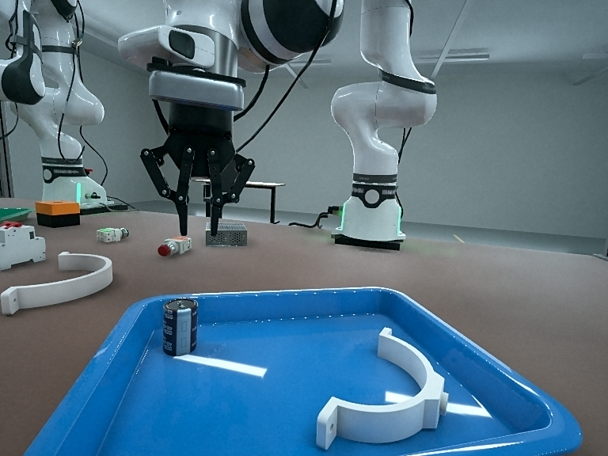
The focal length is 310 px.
### Any idea how far the white curved bracket at (17,298) is from the black capacitor at (176,313)?
~24.6 centimetres

### Tell me the distance from the camera to the white curved bracket at (17,298).
~37.4 centimetres

### closest to cam between the surface at (30,351) and the surface at (341,431)?
The surface at (341,431)

### Has the black capacitor at (176,313) got more than 60 centimetres of space between it and the camera? (Y/N)
N

### Please identify which of the surface at (570,431) and the surface at (200,242) is nearest the camera.
The surface at (570,431)

### Which one is more distant from the lens: the surface at (303,1) or the surface at (537,282)?
The surface at (537,282)

### Give me the range from the camera to the surface at (92,331).
~34.0 centimetres

